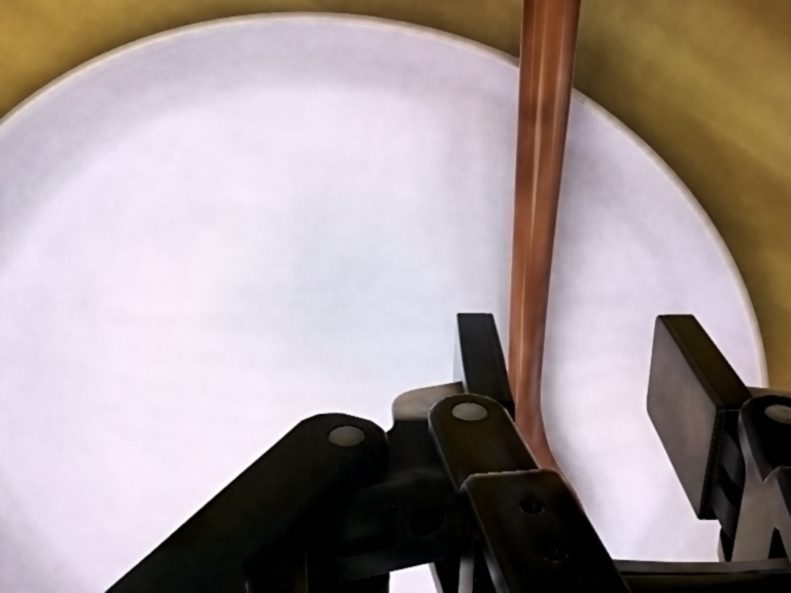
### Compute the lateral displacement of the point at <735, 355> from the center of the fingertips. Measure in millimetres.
It's 56 millimetres to the right.

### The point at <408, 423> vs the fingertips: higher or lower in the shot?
In the shot, the point at <408, 423> appears lower than the fingertips.

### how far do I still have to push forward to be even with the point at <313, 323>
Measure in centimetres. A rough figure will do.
Approximately 7 centimetres.

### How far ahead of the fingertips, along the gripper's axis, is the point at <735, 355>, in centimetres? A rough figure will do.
About 6 centimetres.

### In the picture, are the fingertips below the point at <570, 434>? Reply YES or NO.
NO.

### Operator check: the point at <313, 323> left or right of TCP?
My answer: left.

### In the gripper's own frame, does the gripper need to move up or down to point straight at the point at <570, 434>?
Go down.

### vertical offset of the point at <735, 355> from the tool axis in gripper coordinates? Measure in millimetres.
The gripper should go 26 millimetres down.

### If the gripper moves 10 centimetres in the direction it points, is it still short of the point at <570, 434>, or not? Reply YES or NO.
NO

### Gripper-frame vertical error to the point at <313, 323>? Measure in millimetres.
It's 24 millimetres down.

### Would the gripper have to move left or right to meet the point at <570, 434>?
Should be right.

